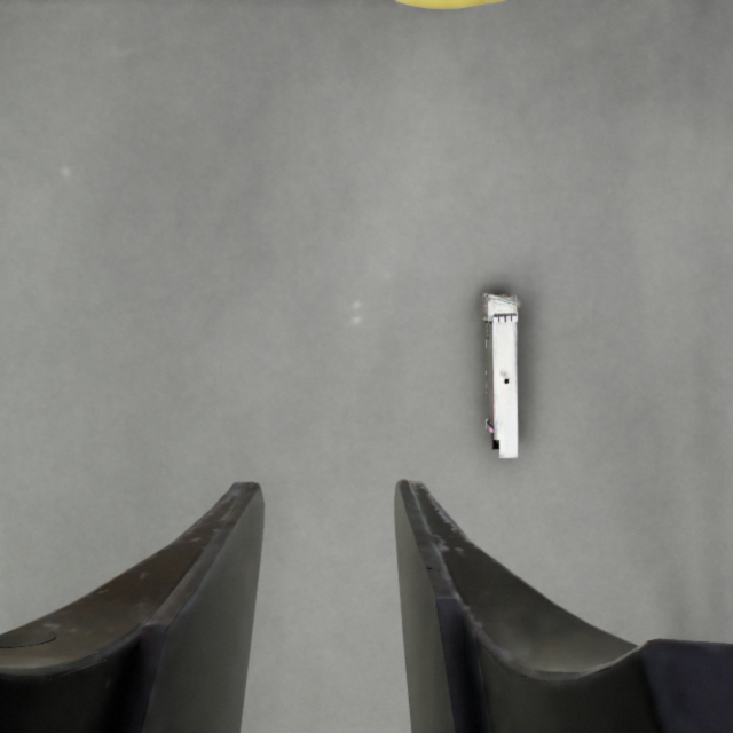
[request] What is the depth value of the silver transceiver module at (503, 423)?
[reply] Approx. 9.4 inches.
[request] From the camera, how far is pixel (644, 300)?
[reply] Approx. 9.8 inches.
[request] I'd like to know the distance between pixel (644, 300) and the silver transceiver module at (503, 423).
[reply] Approx. 2.7 inches.
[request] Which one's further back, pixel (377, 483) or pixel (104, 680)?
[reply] Pixel (377, 483).
